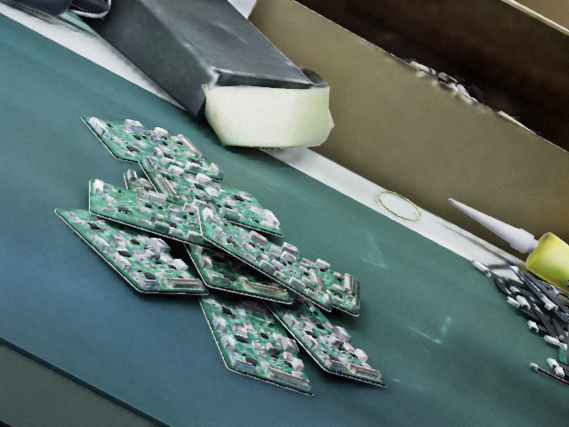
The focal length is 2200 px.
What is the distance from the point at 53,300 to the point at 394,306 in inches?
9.56

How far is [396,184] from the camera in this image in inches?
51.63

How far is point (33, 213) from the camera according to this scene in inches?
39.88

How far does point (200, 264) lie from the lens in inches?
40.45

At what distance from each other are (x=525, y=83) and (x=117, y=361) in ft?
1.63

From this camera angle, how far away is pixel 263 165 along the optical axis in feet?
4.02

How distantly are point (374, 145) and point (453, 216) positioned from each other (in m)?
0.06

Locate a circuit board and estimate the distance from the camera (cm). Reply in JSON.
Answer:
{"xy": [132, 251], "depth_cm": 101.7}

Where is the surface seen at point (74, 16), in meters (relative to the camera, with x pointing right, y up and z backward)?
(-0.134, 0.125, -1.401)

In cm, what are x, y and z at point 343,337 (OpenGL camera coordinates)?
(2.8, -5.9, -104.5)

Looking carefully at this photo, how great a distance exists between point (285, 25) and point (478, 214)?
0.524ft

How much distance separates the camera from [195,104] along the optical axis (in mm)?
1229

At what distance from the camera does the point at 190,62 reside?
1.23m

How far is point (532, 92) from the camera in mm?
1346

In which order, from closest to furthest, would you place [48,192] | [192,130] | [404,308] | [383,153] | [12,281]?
[12,281], [48,192], [404,308], [192,130], [383,153]

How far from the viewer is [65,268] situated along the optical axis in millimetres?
975

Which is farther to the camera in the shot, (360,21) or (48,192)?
(360,21)

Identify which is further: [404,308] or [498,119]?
[498,119]
